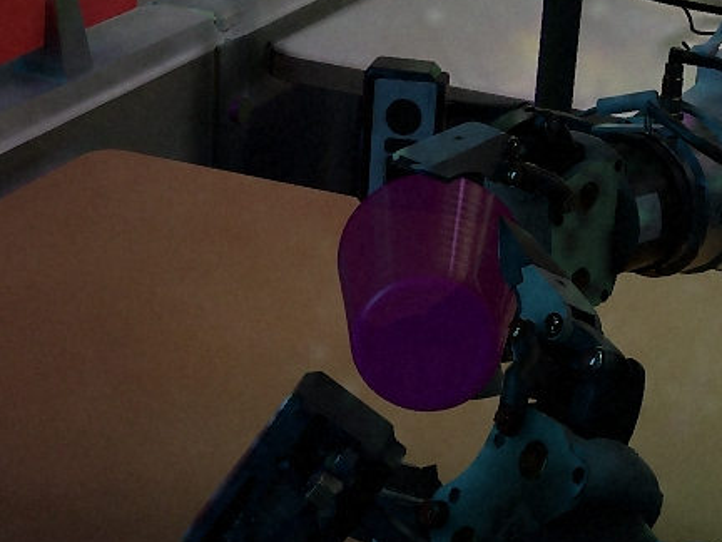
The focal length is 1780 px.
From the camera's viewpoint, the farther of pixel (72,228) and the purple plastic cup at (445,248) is pixel (72,228).
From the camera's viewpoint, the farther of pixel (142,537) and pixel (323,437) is pixel (142,537).
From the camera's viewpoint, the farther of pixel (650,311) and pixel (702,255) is pixel (650,311).
